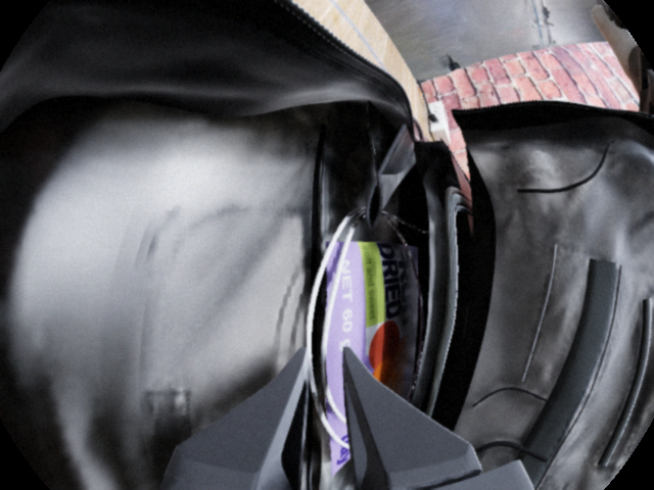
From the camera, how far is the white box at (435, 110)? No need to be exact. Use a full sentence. The depth of the white box at (435, 110) is 65 centimeters.
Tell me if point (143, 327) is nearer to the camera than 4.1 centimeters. Nope
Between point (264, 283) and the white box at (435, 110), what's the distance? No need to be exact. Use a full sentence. The 3D distance between point (264, 283) and the white box at (435, 110) comes to 77 centimeters.
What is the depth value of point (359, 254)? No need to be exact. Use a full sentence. Point (359, 254) has a depth from the camera of 14 centimeters.
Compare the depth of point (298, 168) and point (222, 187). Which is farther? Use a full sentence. When point (298, 168) and point (222, 187) are compared by camera distance, the farther is point (298, 168).
